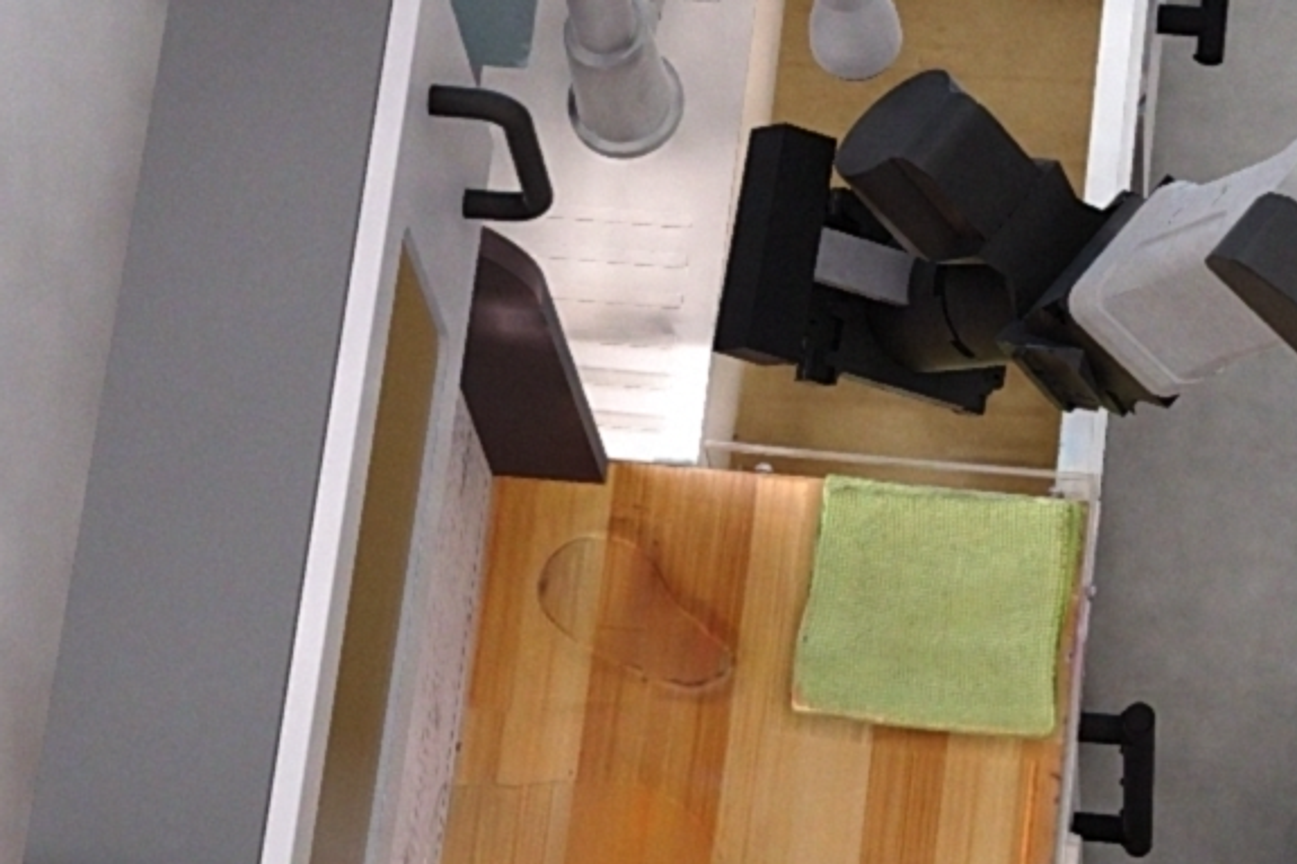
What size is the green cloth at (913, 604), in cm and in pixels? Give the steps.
True span ~ 10.4 cm
Opposite edges: (808, 592), (1062, 622)
Apparent span = sqrt((1062 - 808)**2 + (622 - 592)**2) = 256 px
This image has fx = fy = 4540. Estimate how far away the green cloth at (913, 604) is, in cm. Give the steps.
Depth = focal length * true span / apparent span = 4540 * 10.4 / 256 = 184.4 cm
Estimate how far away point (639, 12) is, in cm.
185.7
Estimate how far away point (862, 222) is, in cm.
182.0
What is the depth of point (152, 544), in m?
1.347
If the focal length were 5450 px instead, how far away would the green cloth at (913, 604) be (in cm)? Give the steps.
Depth = focal length * true span / apparent span = 5450 * 10.4 / 256 = 221.4 cm
